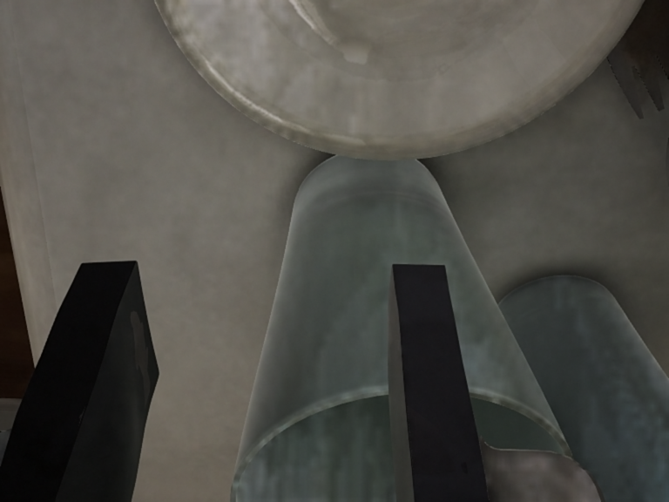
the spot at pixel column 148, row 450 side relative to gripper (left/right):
left
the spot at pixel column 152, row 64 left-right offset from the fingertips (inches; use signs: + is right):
-2
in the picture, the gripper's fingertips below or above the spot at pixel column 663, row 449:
above
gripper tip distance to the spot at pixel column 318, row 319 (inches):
4
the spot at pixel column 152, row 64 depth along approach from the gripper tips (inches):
7
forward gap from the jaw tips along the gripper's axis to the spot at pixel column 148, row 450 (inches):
7
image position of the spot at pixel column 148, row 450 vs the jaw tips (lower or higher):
lower
